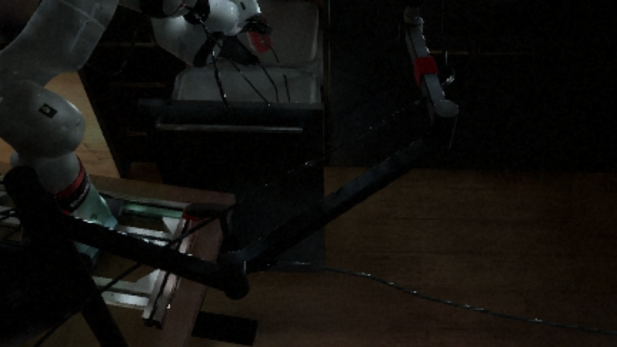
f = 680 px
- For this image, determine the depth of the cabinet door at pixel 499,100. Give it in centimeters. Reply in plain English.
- The depth of the cabinet door at pixel 499,100 is 207 cm.
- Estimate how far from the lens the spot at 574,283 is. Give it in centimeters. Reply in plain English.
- Relative to the camera, the spot at 574,283 sits at a depth of 219 cm.
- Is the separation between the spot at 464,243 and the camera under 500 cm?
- Yes.
